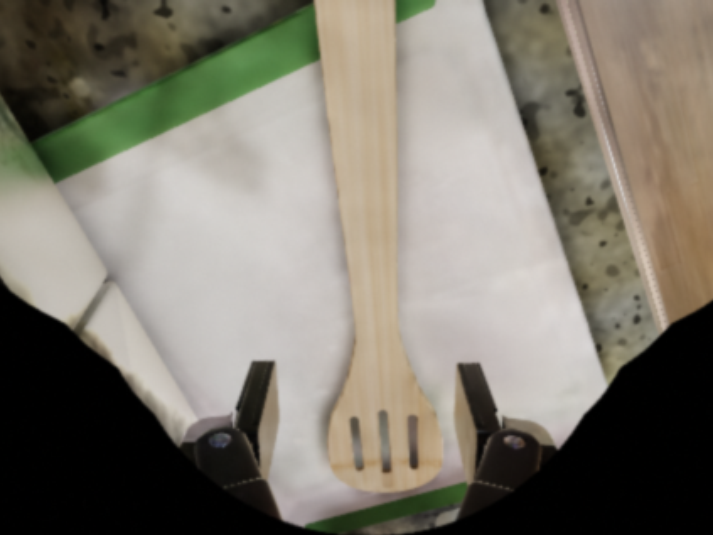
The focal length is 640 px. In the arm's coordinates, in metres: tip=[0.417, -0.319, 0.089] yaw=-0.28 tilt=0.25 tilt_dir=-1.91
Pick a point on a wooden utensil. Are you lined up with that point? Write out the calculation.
Wooden utensil: pixel (363, 61)
Spot straight below the gripper: (368, 244)
Gap right in the picture ≈ -0.003 m
Gap up in the picture ≈ 0.074 m
Picture right, in the arm's axes = (cos(yaw), sin(yaw)) = (cos(-0.28), sin(-0.28)) = (0.961, -0.276)
Picture up, in the arm's axes = (-sin(yaw), cos(yaw)) = (0.276, 0.961)
Move = gap right × picture right + gap up × picture up = -0.003 × (0.961, -0.276) + 0.074 × (0.276, 0.961) = (0.018, 0.072) m
New position = tip + move = (0.417, -0.319) + (0.018, 0.072) = (0.435, -0.247) m
Length of the move = √(0.018² + 0.072²) = 0.074 m
Lined up (within 0.02 m)? 0.074 ≥ 0.02, so no
